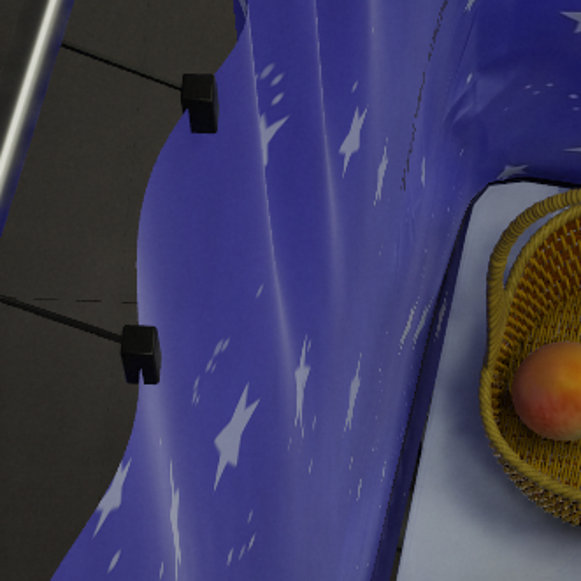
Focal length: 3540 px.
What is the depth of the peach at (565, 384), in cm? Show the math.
Actual size ≈ 6.9 cm
Opposite edges: (565, 342), (565, 440)
Apparent size = 440 − 342 = 98 px
Depth = focal length × actual size / apparent size = 3540 × 6.9 / 98 = 249.2 cm
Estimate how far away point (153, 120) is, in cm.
351.1
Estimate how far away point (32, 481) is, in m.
3.334
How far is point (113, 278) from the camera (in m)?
3.431
